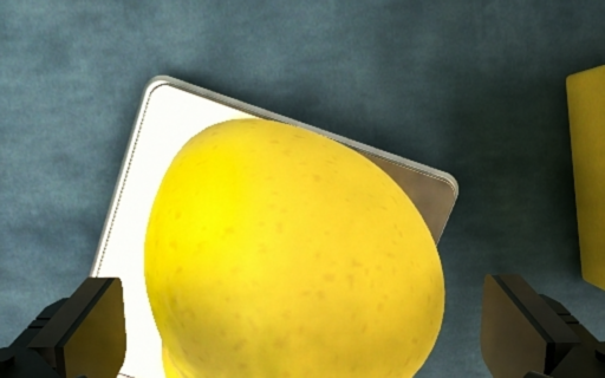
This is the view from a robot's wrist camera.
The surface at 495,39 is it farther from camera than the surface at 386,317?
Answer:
yes
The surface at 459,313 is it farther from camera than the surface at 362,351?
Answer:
yes
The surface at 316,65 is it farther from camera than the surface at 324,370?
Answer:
yes
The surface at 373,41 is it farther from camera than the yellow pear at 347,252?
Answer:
yes
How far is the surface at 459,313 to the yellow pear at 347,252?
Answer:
110 millimetres or so.
